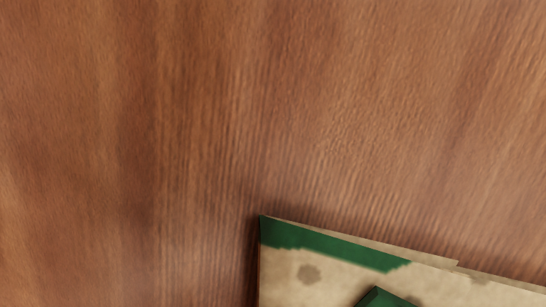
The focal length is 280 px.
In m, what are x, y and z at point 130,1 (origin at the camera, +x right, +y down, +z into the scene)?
(-0.042, -0.044, 0.081)

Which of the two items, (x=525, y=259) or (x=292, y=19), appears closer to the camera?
(x=292, y=19)

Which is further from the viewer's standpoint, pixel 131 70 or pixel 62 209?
pixel 62 209

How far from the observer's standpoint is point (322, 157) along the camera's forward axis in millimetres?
94

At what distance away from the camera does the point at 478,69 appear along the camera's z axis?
8.1 cm

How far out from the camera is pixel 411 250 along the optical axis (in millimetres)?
100

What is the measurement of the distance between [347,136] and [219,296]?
86 mm

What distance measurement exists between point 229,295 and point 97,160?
0.245ft

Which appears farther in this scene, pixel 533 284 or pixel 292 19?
pixel 533 284

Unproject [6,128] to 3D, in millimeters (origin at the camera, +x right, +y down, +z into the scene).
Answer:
(-94, -9, 98)

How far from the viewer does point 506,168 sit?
9.1cm

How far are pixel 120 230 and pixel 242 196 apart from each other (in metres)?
0.052

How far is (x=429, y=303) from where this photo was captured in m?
0.093

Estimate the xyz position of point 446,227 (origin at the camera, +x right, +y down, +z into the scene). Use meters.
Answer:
(0.062, 0.027, 0.100)

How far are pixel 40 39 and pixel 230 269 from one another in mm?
103

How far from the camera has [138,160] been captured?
9.9cm

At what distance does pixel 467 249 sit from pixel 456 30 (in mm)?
76

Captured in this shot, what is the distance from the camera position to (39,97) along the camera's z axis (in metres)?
0.093

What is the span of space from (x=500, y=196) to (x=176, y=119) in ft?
0.369

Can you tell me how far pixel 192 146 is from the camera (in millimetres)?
95

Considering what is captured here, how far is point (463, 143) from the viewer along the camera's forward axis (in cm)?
8.9
